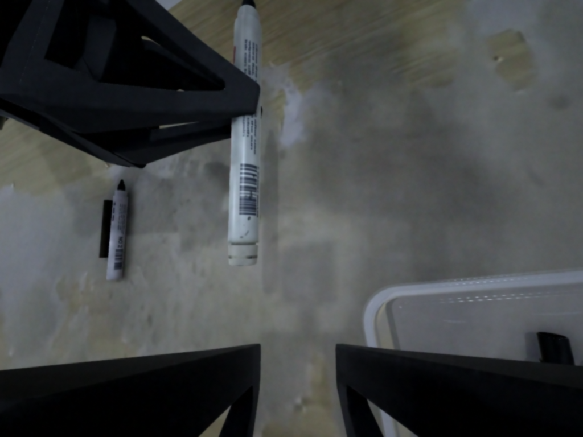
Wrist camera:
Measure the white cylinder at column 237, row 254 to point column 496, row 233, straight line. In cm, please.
16.3
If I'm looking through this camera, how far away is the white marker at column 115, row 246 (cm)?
24.9
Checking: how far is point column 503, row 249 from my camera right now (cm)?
13.4
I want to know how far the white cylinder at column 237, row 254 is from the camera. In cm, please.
9.3
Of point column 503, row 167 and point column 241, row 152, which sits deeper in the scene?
point column 503, row 167
